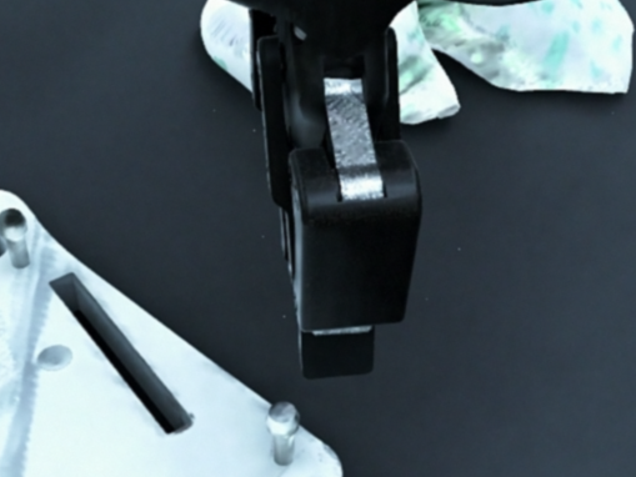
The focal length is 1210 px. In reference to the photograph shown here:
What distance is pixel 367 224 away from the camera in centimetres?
26.7

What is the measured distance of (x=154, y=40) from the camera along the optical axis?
661 millimetres

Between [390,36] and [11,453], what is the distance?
0.725 feet

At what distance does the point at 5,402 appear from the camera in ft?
1.470

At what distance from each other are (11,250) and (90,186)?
86 mm

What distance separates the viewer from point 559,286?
20.57 inches

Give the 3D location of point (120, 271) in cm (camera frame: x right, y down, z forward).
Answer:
(-8.6, 1.4, 53.0)

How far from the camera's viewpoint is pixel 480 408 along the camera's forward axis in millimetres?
473

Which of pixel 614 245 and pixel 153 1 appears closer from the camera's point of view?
pixel 614 245

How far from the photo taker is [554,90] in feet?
2.062

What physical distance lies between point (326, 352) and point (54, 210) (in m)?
0.246

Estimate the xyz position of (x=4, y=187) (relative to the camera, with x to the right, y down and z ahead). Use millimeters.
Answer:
(-145, -23, 571)

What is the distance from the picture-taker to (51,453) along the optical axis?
1.413ft

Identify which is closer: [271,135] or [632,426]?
[271,135]

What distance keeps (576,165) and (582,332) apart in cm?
11.1

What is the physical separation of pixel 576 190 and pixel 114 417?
250 millimetres

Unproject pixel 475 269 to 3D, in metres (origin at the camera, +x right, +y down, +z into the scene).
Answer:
(0.069, 0.013, 0.531)

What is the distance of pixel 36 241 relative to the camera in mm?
512

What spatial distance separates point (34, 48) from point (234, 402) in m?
0.289

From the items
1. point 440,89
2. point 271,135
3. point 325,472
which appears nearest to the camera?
point 271,135

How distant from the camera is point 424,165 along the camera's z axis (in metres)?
0.583

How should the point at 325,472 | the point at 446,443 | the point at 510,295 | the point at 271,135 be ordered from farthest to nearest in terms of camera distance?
the point at 510,295
the point at 446,443
the point at 325,472
the point at 271,135

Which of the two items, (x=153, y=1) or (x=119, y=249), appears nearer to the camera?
(x=119, y=249)
